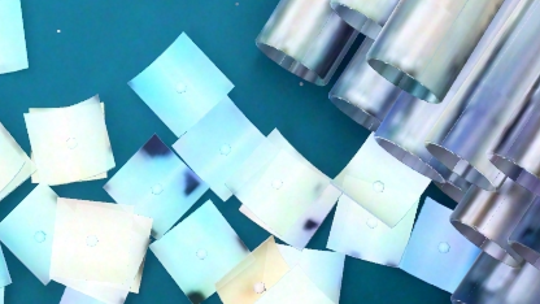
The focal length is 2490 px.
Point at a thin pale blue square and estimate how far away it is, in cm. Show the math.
Pixel: (161, 172)
Edges: (128, 160), (184, 214)
Size in pixels = √((184 - 128)² + (214 - 160)²) = 78 px
Actual size ≈ 1.5 cm
Depth = focal length · actual size / size in pixels = 2490 · 1.5 / 78 = 47.9 cm
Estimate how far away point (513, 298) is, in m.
0.446
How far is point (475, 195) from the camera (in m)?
0.440
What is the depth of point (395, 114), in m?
0.447
